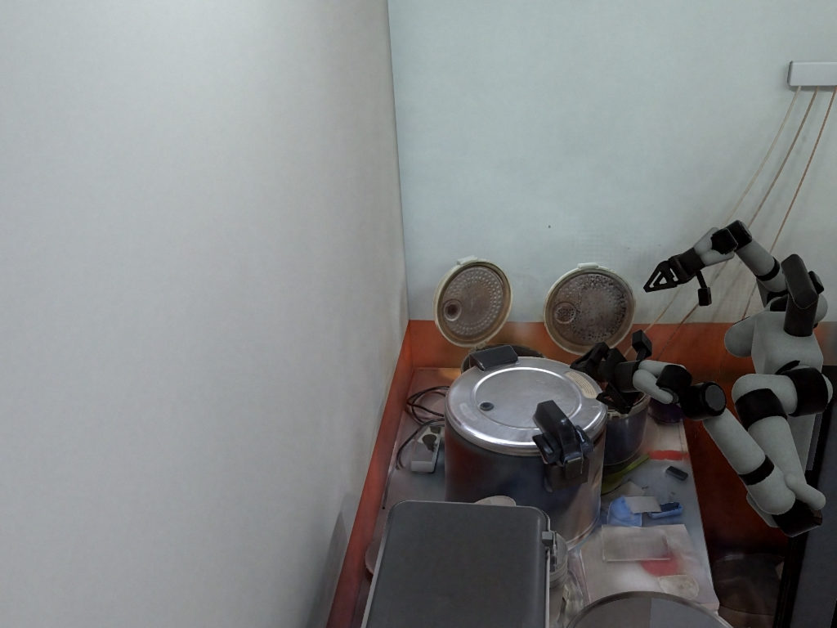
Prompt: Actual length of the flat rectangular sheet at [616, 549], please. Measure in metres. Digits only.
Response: 0.15

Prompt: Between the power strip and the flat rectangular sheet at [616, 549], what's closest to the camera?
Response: flat rectangular sheet

